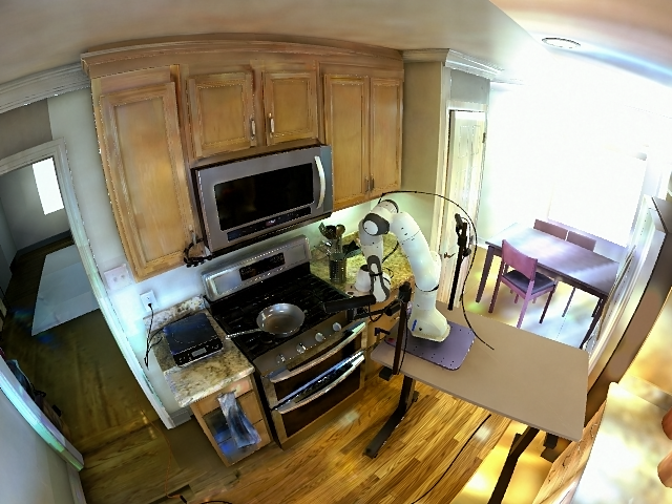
Input: Range to the cabinet door seen at (384, 174), in m?
Output: Roughly 2.21 metres from the viewpoint.
Input: From this vantage point, how far off is the metal frying pan seen at (281, 324), in m?
Output: Its depth is about 1.75 metres.
Input: Straight-line distance, the microwave seen at (252, 207) to the oven door seen at (292, 412), in m?
Output: 1.21 metres
Input: Tell me the distance between the metal frying pan seen at (281, 324) and the cabinet door seen at (384, 174). Give it in m.
Output: Estimated: 1.23 metres.
Input: At what distance from the camera does the oven door seen at (292, 412) appear, in m?
Output: Estimated at 1.76 metres.
Input: How far do you reckon the portable induction cooktop seen at (195, 330) is from point (327, 106), in m?
Output: 1.43 metres
